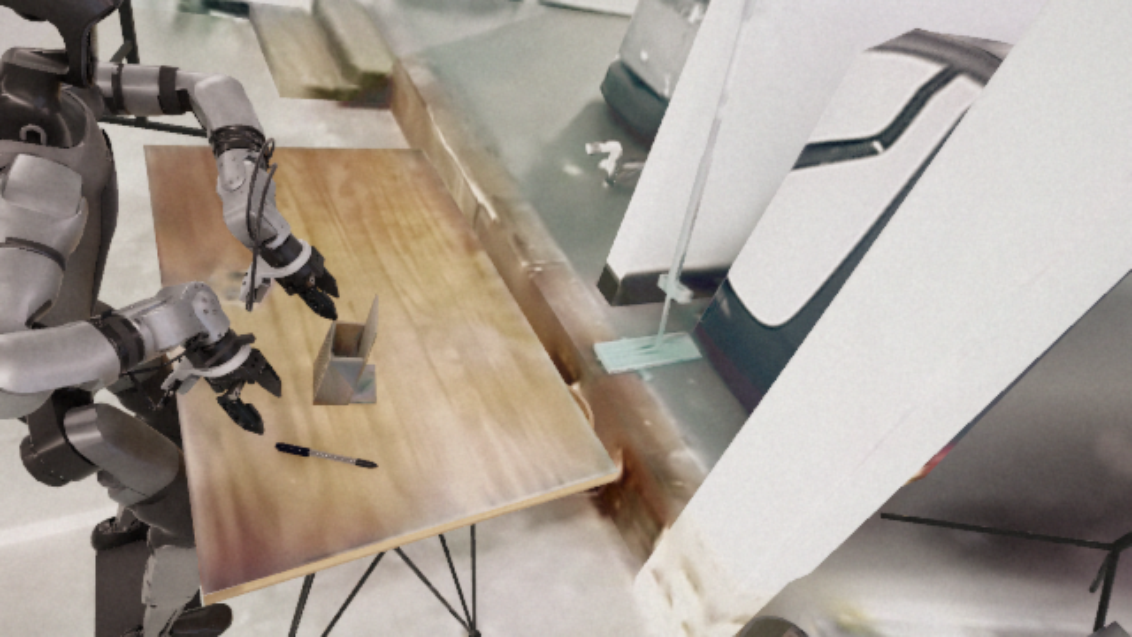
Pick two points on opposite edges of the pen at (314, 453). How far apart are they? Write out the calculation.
Real size ≈ 14.5 cm
Edges: (274, 445), (378, 466)
Apparent size = √((378 - 274)² + (466 - 445)²) = 106 px
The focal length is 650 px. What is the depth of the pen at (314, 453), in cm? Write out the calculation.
Distance = focal length · real size / apparent size = 650 · 14.5 / 106 = 88.9 cm
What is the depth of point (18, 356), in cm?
56.5
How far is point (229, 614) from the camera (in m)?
1.375
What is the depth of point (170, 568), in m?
1.144
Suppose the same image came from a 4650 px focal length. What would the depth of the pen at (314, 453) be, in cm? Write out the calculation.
Distance = focal length · real size / apparent size = 4650 · 14.5 / 106 = 636.1 cm
